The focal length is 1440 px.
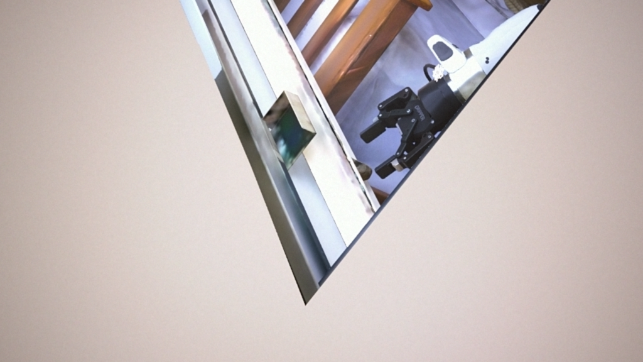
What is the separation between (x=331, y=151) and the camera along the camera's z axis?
210.2 cm

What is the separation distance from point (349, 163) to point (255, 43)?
0.401 meters

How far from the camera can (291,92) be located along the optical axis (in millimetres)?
2244

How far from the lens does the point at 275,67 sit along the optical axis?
2.306 meters

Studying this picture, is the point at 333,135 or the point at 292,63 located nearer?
the point at 333,135

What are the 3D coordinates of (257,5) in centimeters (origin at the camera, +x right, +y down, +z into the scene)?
(-10.8, -29.4, 242.0)

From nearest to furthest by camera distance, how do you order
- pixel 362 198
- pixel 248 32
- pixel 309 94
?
pixel 362 198 → pixel 309 94 → pixel 248 32

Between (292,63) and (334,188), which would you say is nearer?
(334,188)

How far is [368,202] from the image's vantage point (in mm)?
2005

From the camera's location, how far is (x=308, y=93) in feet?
7.247

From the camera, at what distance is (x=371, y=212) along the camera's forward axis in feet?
6.523

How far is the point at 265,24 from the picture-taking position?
2378 millimetres

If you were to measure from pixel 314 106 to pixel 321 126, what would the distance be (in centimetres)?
5.1

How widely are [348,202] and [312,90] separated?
25.8cm

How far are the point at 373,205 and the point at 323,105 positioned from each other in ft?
0.850

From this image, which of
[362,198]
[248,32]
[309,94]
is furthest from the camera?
[248,32]

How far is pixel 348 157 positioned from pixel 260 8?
0.429m

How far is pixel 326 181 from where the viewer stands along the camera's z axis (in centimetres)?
208.7

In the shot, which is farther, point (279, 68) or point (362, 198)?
point (279, 68)

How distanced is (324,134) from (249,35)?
1.141 feet

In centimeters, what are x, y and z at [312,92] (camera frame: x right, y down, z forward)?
(-1.4, -13.7, 221.3)

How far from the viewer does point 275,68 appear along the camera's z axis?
230.5 cm

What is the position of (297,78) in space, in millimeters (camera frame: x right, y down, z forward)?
(-37, -160, 2243)
